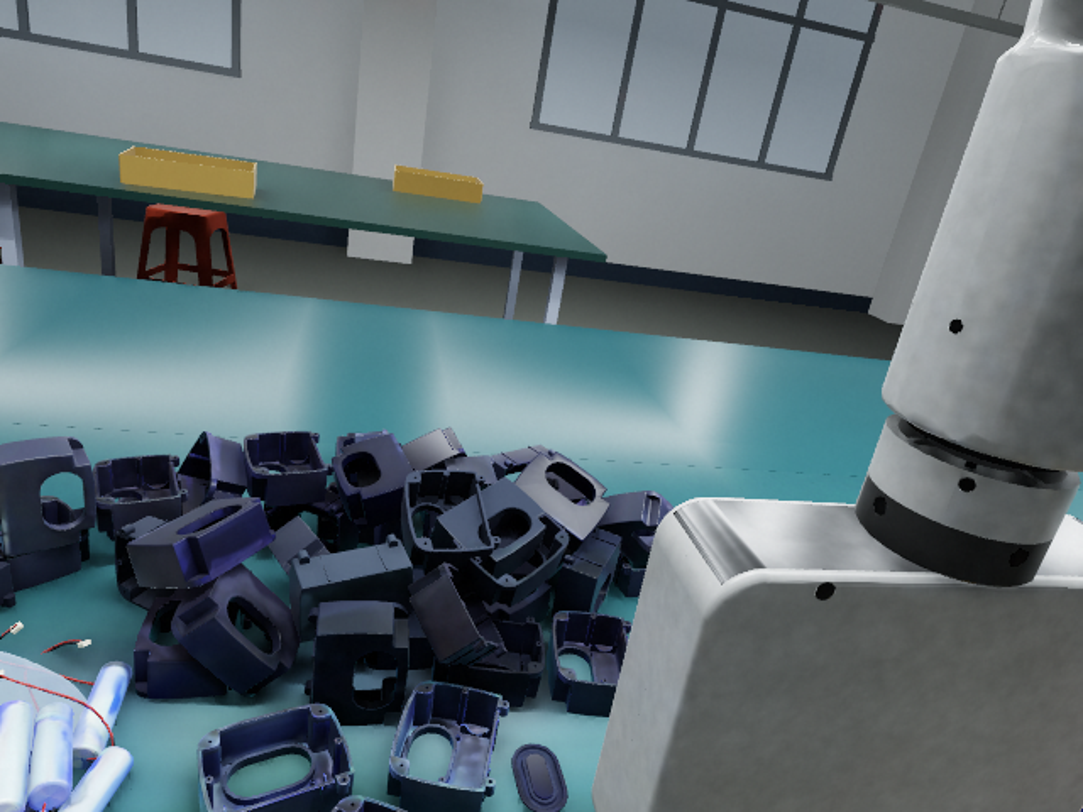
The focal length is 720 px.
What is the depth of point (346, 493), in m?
0.56
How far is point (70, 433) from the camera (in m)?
0.75
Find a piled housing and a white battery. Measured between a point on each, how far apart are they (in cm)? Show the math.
Piled housing: at (384, 621), depth ≈ 45.3 cm
White battery: at (51, 792), depth ≈ 36.6 cm
Difference across the image ≈ 16.3 cm
Depth difference = 45.3 - 36.6 = 8.7 cm
Distance = √(difference across the image² + depth difference²) = √(16.3² + 8.7²) = 18.5 cm
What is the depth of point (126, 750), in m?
0.41
